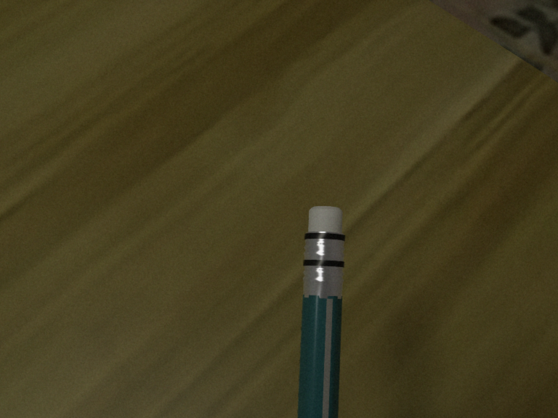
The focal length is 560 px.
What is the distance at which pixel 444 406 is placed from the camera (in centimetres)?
20.5

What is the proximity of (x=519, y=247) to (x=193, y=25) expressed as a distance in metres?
0.191

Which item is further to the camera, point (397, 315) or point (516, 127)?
point (516, 127)

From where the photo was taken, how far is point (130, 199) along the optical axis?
0.814ft

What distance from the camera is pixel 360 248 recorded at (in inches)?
9.19

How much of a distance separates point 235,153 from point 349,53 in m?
0.079

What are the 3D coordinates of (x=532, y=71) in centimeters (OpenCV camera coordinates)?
(12.5, -6.8, 27.0)

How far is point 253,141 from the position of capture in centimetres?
25.8

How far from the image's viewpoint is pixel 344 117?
26.2 centimetres

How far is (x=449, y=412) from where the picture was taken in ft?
0.669

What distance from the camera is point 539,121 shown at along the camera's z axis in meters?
0.257

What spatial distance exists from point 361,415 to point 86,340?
0.356 feet

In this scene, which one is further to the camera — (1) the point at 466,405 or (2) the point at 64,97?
(2) the point at 64,97

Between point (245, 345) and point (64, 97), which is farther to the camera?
point (64, 97)

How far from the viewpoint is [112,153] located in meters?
0.259

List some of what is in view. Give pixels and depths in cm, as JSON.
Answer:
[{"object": "teal pencil", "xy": [312, 377], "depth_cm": 10.3}]

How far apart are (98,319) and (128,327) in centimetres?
1.3

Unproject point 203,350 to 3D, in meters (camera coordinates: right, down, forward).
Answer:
(-0.029, 0.054, 0.218)
